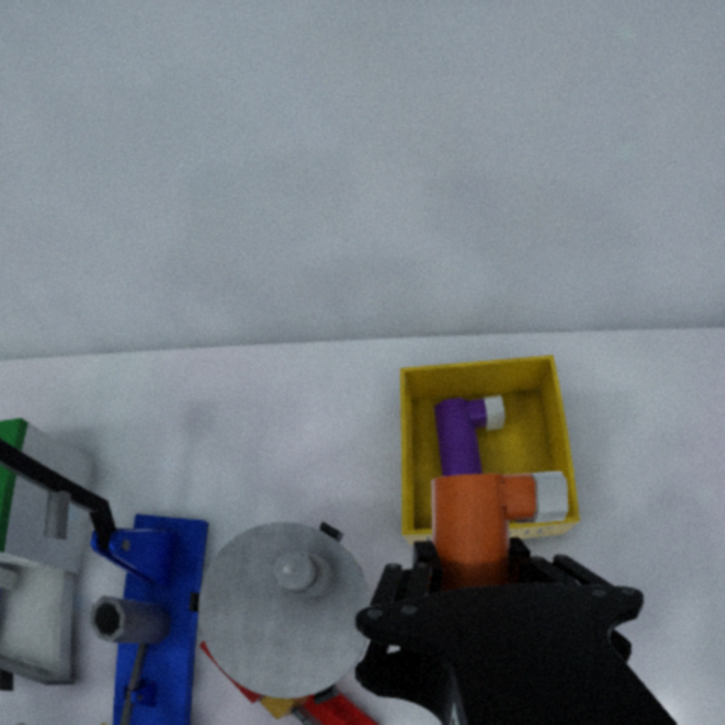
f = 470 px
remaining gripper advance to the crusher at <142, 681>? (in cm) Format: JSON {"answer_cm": 10.9}
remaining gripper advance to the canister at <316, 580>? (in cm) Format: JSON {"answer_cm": 2.4}
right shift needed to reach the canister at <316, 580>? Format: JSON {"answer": false}
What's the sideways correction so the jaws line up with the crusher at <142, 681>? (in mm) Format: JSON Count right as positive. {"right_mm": -231}
